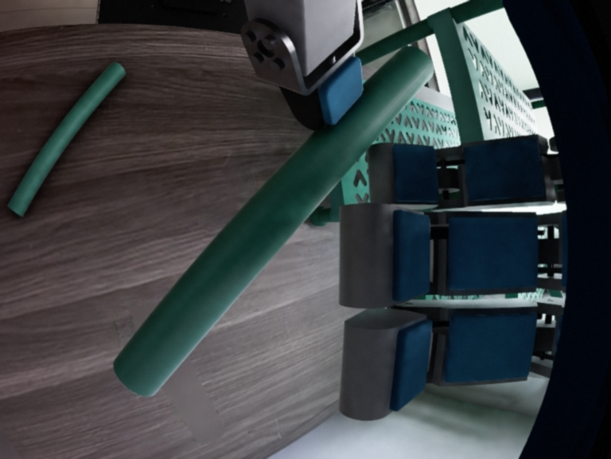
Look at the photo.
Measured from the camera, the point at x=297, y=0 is 5.9 centimetres away.
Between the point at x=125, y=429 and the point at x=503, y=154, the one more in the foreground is the point at x=503, y=154.
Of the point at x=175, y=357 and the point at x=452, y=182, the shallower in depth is the point at x=175, y=357.
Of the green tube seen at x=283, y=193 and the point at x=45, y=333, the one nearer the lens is the green tube seen at x=283, y=193.
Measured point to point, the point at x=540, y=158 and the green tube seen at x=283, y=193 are 9.8 centimetres apart.
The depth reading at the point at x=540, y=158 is 9.3 centimetres.
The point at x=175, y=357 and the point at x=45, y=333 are 24.6 centimetres apart.
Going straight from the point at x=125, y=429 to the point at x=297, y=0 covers 39.3 centimetres.
